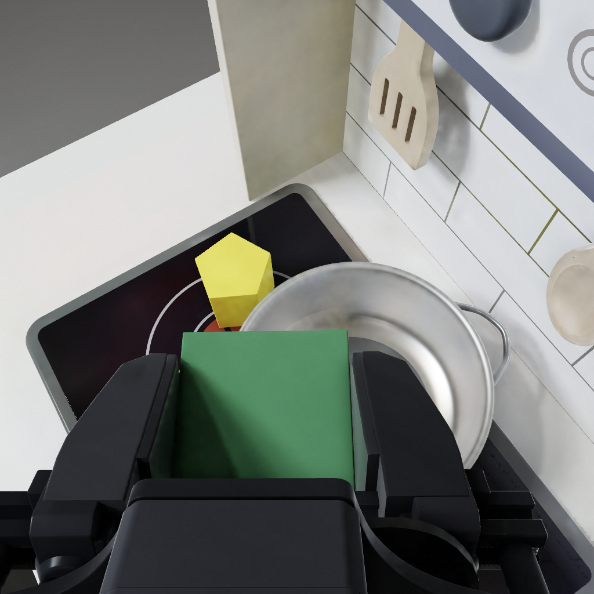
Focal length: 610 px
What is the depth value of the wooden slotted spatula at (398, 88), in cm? Approximately 26.4 cm.
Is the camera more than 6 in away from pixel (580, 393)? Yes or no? Yes.
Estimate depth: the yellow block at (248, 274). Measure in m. Approximately 0.316 m.
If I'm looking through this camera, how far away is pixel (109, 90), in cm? Approximately 116.8 cm.
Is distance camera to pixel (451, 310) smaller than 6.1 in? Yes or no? No.
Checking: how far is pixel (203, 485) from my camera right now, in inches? Approximately 2.9 in.
